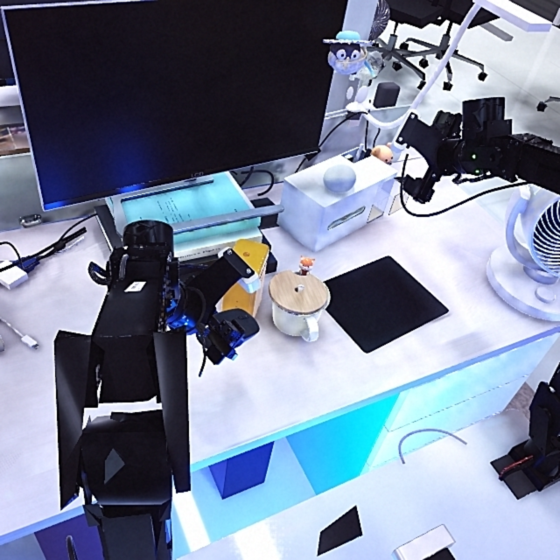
depth at the plush toy located at 346,49	88.5 cm
the wooden mug lid located at 311,302 camera range	93.0 cm
true distance the plush toy located at 346,49 to the white mug located at 299,324	45.2 cm
the grey ball located at 345,178 distance from lens	107.2 cm
lens-to-surface at 130,285 distance	48.2 cm
